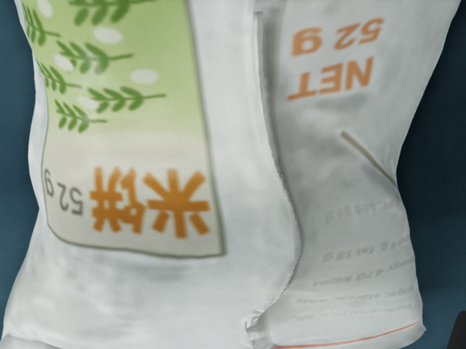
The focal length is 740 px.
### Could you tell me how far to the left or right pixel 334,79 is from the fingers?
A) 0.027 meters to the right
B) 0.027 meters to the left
A)

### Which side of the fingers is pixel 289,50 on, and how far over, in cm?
1.7 centimeters to the right

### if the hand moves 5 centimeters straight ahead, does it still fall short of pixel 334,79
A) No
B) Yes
A)

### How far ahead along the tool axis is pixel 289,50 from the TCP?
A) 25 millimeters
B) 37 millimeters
A)

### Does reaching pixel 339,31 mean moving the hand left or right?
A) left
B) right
B)

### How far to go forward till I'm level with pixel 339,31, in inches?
1.1 inches

